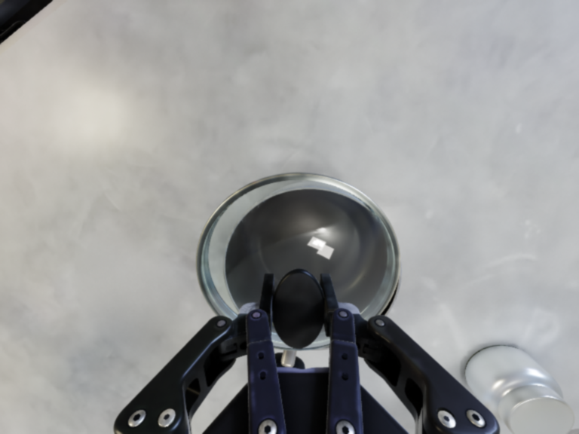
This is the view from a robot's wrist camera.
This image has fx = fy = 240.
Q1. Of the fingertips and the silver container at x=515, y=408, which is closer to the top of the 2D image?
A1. The fingertips.

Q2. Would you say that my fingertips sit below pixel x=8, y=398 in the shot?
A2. No.

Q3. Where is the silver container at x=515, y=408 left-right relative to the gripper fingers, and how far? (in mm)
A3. Right by 229 mm.

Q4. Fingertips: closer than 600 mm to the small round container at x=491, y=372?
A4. Yes.

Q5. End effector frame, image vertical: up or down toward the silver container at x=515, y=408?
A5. Down.

